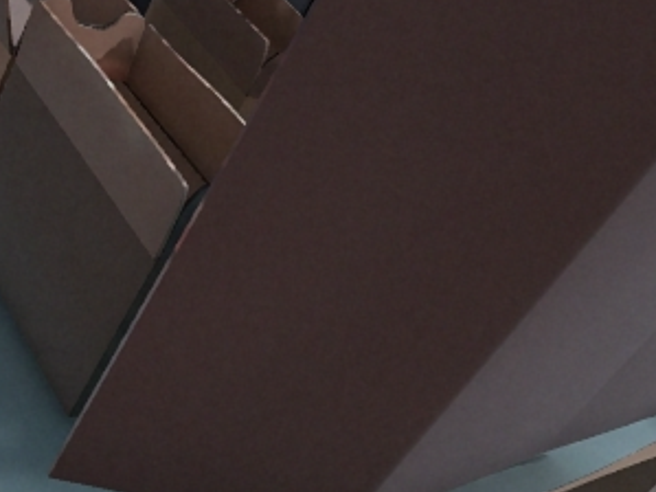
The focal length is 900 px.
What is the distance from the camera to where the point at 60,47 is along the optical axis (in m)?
0.57

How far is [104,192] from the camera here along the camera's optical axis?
0.55 metres

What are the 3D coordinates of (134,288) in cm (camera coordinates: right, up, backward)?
(-11.7, -2.5, -52.4)

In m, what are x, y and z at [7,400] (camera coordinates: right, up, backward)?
(-0.205, -0.098, -0.552)

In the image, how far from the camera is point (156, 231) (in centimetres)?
50.9

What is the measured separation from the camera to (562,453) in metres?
0.90

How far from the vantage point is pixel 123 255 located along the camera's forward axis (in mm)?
531

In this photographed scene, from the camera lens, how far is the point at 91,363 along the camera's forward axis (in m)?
0.55

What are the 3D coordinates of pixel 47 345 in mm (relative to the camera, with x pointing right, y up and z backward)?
(-190, -67, -584)

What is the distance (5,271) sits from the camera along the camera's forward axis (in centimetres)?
62.1

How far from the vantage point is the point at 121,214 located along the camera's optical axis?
1.749 feet

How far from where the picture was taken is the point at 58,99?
0.58m
